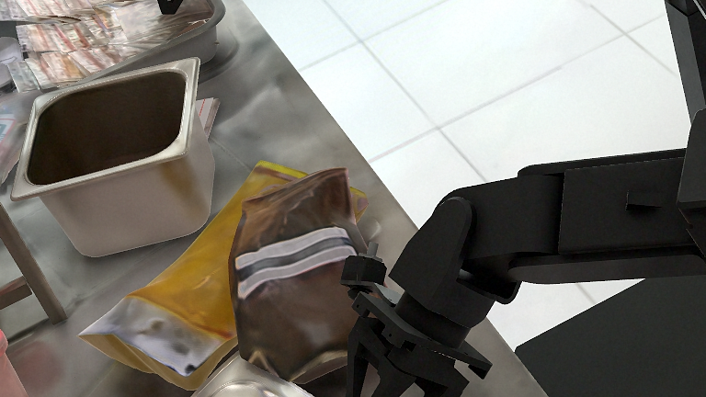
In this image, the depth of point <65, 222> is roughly 150 cm.
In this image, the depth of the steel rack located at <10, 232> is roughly 142 cm.
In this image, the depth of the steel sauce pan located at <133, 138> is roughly 160 cm.
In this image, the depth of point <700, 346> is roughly 204 cm.
